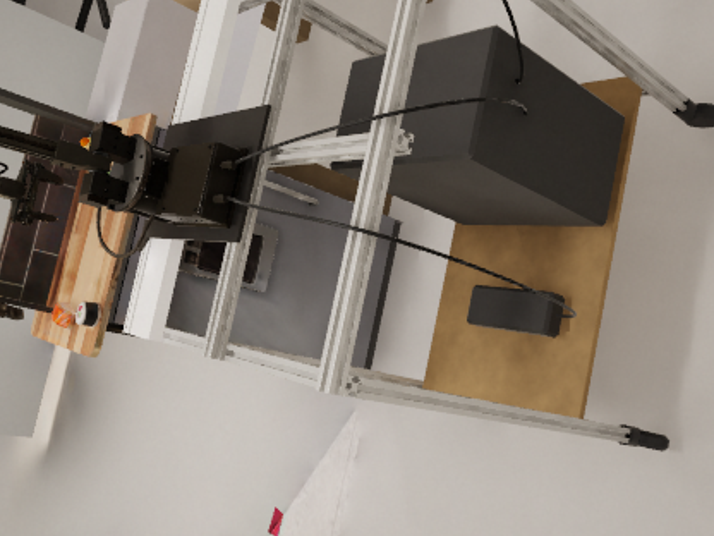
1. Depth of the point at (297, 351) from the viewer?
1370 millimetres.
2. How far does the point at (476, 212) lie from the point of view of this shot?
1088 millimetres.
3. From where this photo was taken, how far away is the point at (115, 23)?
1384 millimetres.
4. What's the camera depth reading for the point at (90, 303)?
1087 millimetres.
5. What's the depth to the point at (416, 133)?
894 millimetres.
